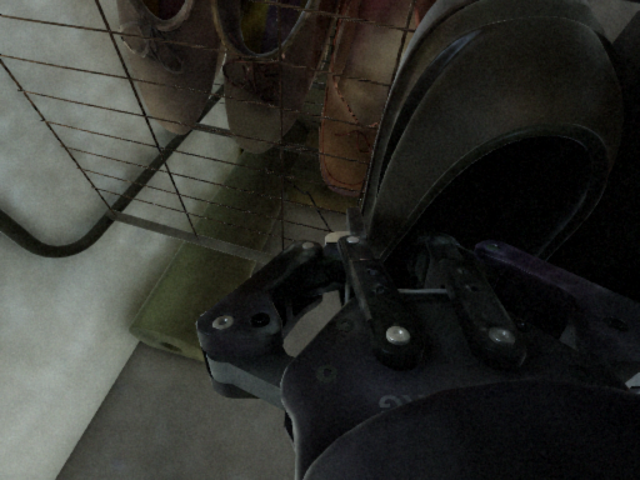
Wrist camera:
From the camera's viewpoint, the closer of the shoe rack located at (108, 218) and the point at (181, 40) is the point at (181, 40).
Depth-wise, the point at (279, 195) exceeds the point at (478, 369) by 60.0 cm.
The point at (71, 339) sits 38.5 cm from the camera.
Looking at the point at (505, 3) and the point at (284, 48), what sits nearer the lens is the point at (505, 3).
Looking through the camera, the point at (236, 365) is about 8.2 cm away.
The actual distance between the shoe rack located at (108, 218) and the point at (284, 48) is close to 29.0 cm.
